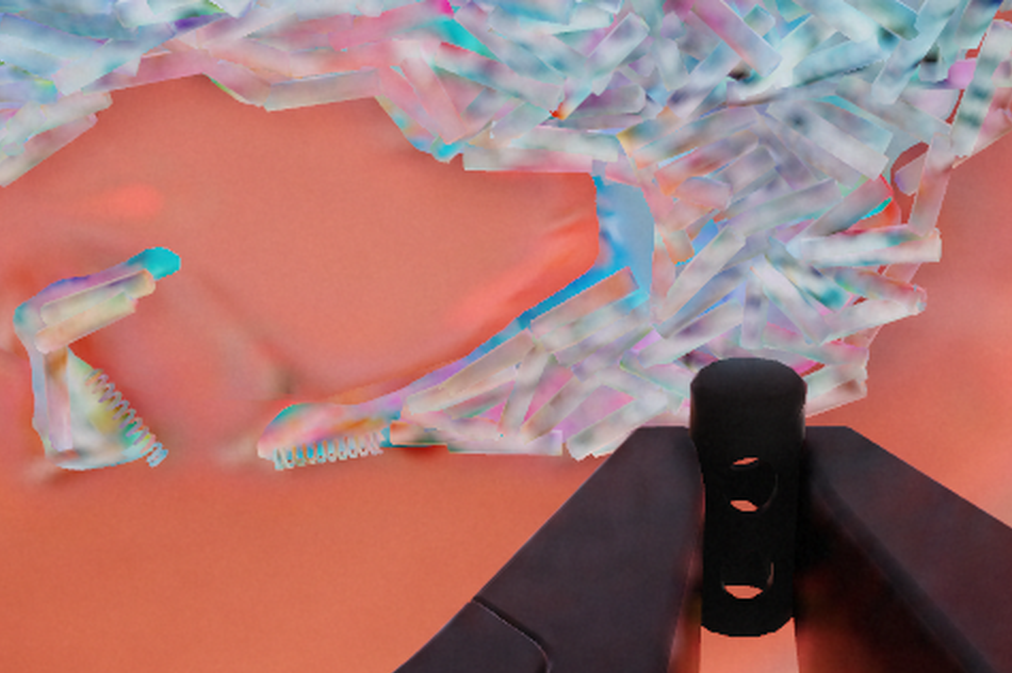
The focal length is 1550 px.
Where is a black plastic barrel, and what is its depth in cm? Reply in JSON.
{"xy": [759, 412], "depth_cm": 10.1}
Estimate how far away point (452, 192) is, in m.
0.159
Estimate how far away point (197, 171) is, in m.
0.158
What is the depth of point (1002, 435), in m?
0.151
